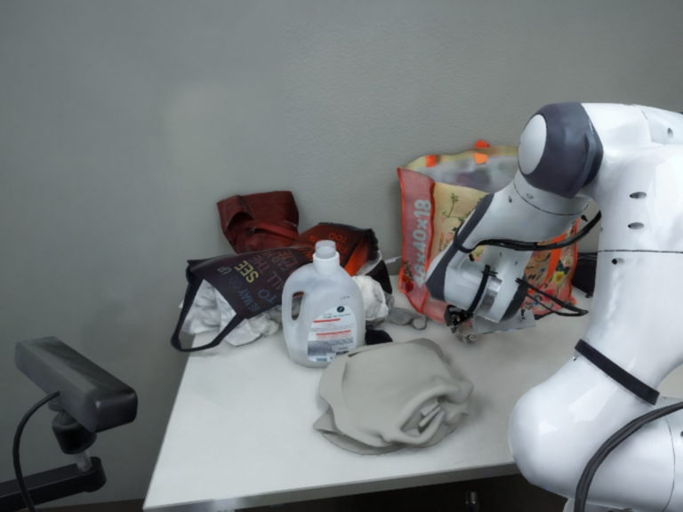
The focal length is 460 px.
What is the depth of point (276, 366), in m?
1.102
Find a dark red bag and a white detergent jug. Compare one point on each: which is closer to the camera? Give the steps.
Dark red bag: pixel (277, 214), depth ≈ 128.0 cm
White detergent jug: pixel (323, 287), depth ≈ 100.6 cm
Comparison: 100.6 < 128.0
Answer: white detergent jug
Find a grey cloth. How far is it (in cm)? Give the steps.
Position in the image: (361, 392)
Edges: (329, 406), (473, 385)
Span in the image = sqrt((473 - 329)^2 + (406 - 385)^2) = 146 px
True span ≈ 28.3 cm
Distance = focal length * true span / span in the image = 460 * 28.3 / 146 = 89.2 cm
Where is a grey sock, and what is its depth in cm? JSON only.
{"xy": [403, 316], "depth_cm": 124.2}
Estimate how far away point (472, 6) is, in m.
1.195
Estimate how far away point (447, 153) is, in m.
1.354
